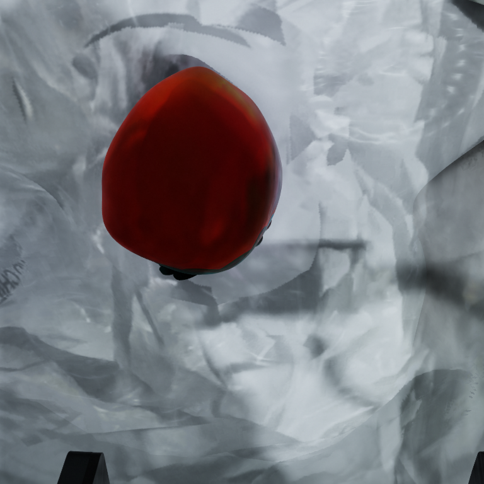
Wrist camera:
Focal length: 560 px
Robot: what's my move to the spot at pixel (49,42) in my own frame, on all axes? In centimetres, please. Reply in plain English.
Answer:
Getting the fingertips onto the spot at pixel (49,42) requires moving 6.3 cm to the left, 7.7 cm up and 6.9 cm forward.
How far is the spot at pixel (38,148) laterally from where the fingertips are? In centimetres, please. Reply in plain English.
Answer:
The side offset from the fingertips to the spot at pixel (38,148) works out to 7.0 cm to the left.
How far past the fingertips, in the pointing direction, is the spot at pixel (280,341)? In centimetres, please. Reply in plain English.
Answer:
Looking down the gripper's axis, the fingertips are behind the spot at pixel (280,341) by 7.2 cm.
From the fingertips, how far forward (along the gripper axis) is the spot at pixel (38,148)? In centimetres, please. Reply in plain English.
Answer:
Only counting the approach direction, the spot at pixel (38,148) is forward of the fingertip plane by 6.6 cm.
Is the gripper pointing at the spot at pixel (280,341) tightly enough, meaning within 4 cm?
Answer:
yes
